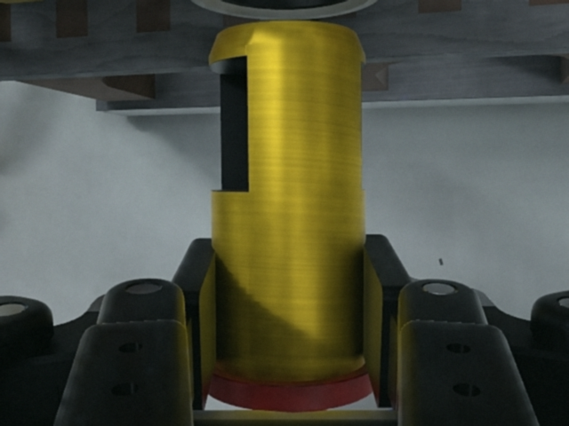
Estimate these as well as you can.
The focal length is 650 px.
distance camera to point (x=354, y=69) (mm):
124
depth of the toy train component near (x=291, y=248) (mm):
120
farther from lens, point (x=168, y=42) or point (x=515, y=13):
point (x=168, y=42)
